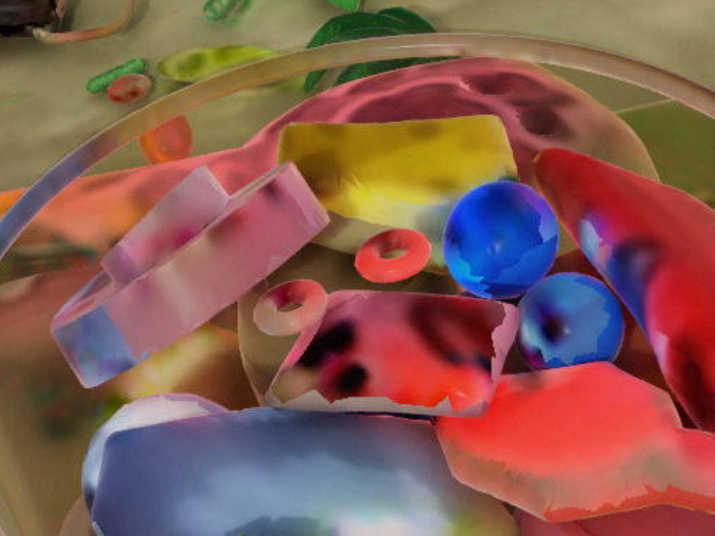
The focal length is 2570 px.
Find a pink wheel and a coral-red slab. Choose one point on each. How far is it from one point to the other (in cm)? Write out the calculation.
Pink wheel: pixel (272, 221), depth ~ 42.0 cm
Coral-red slab: pixel (520, 444), depth ~ 39.4 cm
Difference in the image plane ~ 5.2 cm
Depth difference = 42.0 - 39.4 = 2.6 cm
Total distance = sqrt(difference in the image plane**2 + depth difference**2) = sqrt(5.2**2 + 2.6**2) = 5.8 cm
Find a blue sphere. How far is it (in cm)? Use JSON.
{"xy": [512, 250], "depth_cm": 42.9}
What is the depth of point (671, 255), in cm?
41.5
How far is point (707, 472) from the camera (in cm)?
36.7
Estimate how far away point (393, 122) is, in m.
0.470
